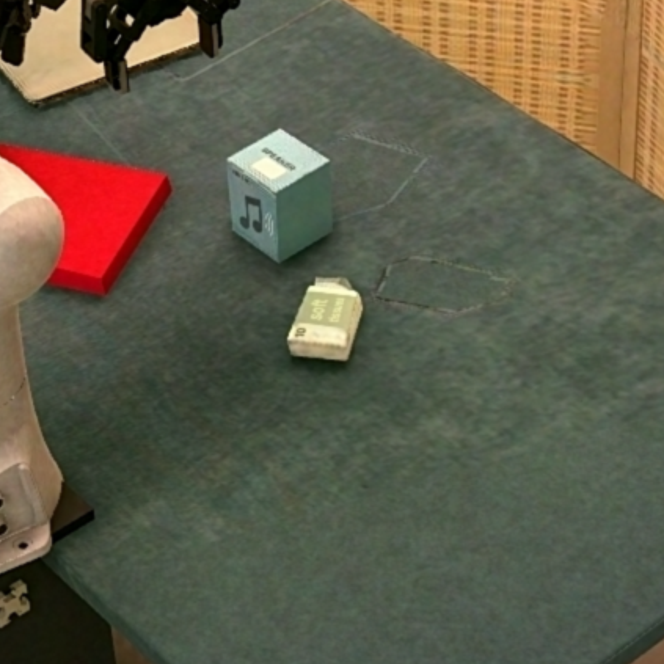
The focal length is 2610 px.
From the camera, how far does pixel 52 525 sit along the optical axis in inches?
87.24

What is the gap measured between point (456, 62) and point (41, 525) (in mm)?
1537

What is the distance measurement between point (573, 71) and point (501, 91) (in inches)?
4.37

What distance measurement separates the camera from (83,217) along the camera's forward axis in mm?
2508

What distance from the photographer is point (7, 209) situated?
194.3 centimetres

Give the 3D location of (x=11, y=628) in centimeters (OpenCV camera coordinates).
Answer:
(-27.7, 25.7, 226.1)

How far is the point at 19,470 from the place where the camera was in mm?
2161

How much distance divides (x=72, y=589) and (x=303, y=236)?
424 millimetres

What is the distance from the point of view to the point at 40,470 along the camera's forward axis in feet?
7.204

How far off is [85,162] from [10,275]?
2.073 feet

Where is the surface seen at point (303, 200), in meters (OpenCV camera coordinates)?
(-0.027, -0.124, 2.461)

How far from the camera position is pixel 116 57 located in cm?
224.4

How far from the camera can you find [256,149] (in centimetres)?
247.6

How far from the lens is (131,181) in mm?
2548

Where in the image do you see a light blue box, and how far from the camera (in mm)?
[261,206], 2458 mm
